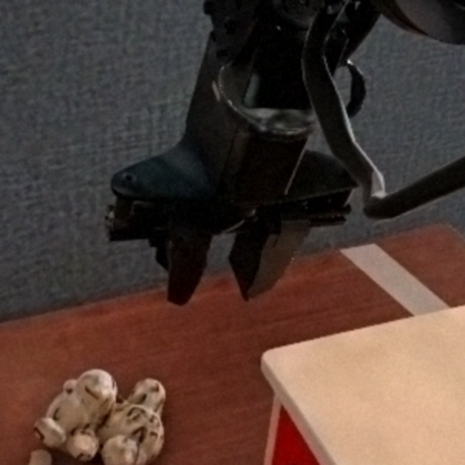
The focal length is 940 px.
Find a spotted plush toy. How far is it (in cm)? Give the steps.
Pixel: (119, 425)
Endpoints: (53, 400), (163, 434)
Size in the image = √((163 - 53)² + (434 - 400)²) = 115 px
True size ≈ 5.8 cm
Distance from the camera = focal length · true size / size in the image = 940 · 5.8 / 115 = 47.4 cm
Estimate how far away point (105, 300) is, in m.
0.584
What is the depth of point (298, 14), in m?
0.293
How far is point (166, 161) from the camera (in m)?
0.349
